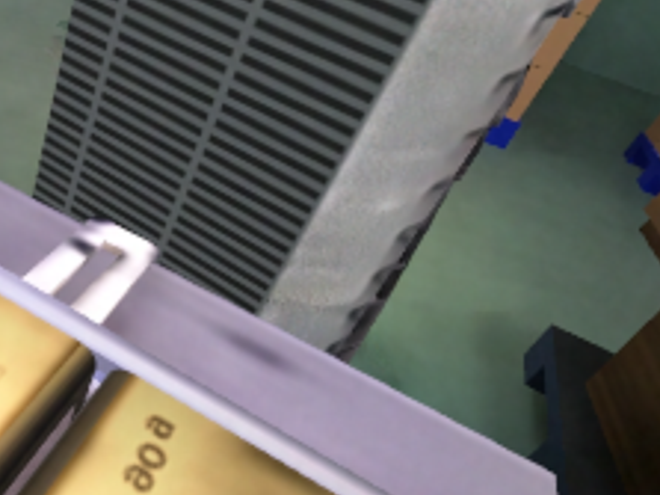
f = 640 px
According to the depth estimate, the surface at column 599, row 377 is 74.0 inches from the camera.
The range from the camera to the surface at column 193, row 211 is 23.7 inches.
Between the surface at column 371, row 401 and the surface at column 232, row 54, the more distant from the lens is the surface at column 232, row 54.
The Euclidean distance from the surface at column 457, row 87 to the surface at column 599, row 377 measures 60.2 inches.
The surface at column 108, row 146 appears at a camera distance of 23.6 inches.
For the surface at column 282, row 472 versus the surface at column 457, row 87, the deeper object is the surface at column 457, row 87.
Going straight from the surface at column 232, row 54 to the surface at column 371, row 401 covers 13.9 inches.
